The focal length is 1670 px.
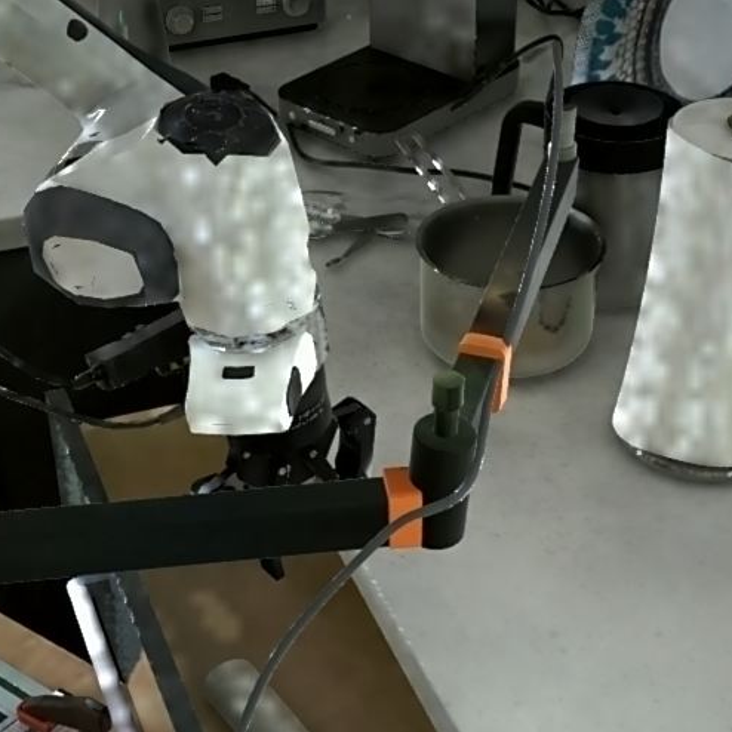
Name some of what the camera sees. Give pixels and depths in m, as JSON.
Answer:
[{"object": "steel measuring spoons", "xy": [317, 223], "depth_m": 1.734}, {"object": "white paper towel roll", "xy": [700, 280], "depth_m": 1.299}]

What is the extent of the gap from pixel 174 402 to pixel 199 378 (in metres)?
0.95

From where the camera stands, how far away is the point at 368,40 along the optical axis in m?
2.15

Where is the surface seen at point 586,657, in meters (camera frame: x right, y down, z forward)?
(0.162, 0.214, 1.214)

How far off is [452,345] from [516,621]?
335 millimetres

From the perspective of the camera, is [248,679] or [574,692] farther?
[248,679]

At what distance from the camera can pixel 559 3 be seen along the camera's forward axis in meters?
2.18

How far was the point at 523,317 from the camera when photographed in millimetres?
793

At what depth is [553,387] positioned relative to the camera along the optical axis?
1505 millimetres

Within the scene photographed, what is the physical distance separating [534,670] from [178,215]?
17.23 inches

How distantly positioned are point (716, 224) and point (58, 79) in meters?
0.50

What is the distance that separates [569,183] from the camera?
0.88 m

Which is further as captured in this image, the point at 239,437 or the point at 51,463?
the point at 51,463

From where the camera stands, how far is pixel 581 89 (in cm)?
162.8

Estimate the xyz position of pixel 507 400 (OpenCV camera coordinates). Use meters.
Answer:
(0.126, 0.031, 1.488)

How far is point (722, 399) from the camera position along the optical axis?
1.35 meters

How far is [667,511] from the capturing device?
1.35 metres
